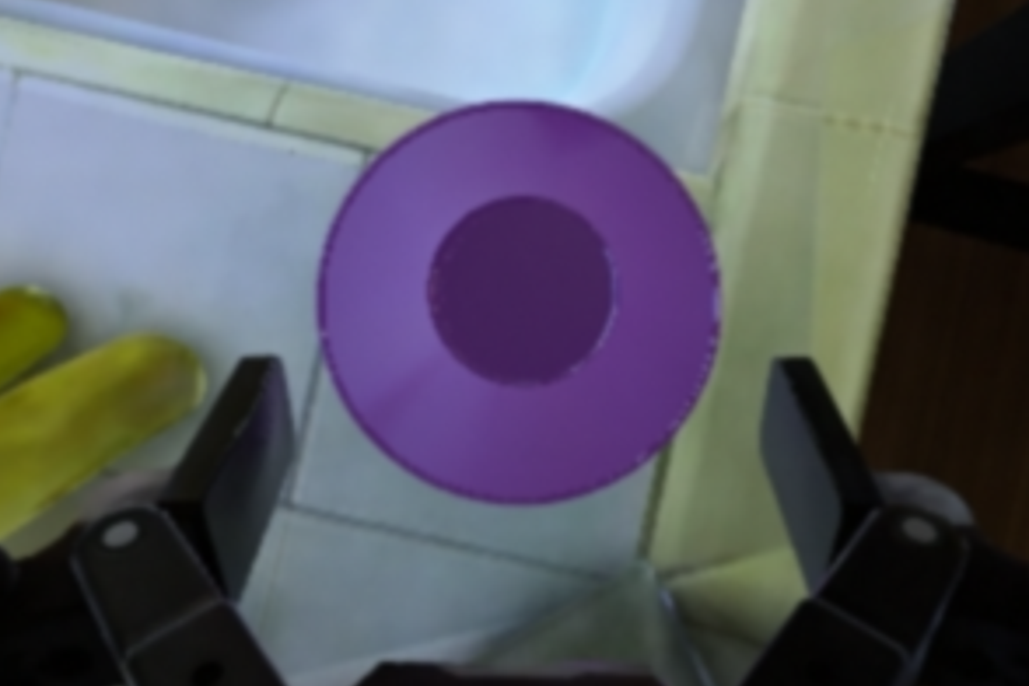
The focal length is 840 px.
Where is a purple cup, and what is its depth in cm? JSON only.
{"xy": [516, 369], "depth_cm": 23.8}
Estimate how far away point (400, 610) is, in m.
0.256
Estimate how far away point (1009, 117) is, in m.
0.634
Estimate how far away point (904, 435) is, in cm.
118.5
